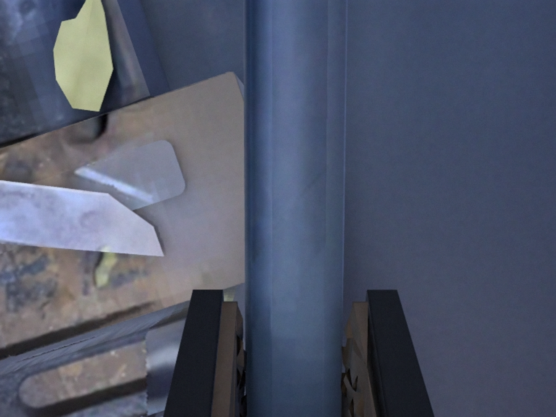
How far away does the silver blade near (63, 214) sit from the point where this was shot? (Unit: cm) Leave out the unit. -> 16.9
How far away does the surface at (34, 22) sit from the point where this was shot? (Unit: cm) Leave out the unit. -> 17.7
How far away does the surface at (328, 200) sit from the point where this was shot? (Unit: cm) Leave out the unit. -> 8.3
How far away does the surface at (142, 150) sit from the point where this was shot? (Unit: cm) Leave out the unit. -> 16.9
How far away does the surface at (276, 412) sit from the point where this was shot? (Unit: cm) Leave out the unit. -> 8.6
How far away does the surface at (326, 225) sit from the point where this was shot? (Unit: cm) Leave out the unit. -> 8.3
